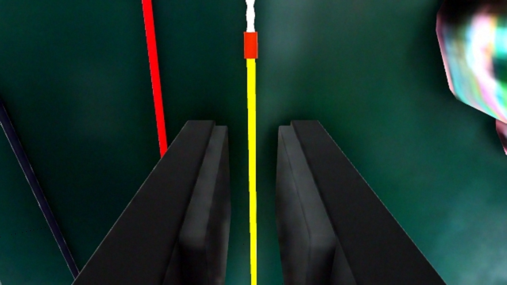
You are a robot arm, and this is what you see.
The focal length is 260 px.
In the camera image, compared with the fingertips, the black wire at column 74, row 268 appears lower.
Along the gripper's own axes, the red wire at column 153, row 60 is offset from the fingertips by 0.9 inches left, 1.1 inches up and 0.2 inches forward.
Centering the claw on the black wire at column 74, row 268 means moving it 2.4 inches left and 1.6 inches down.
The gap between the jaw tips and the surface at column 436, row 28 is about 2.1 inches.
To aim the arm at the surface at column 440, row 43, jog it 1.7 inches right and 1.2 inches up.
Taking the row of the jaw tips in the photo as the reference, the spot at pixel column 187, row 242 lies below it.
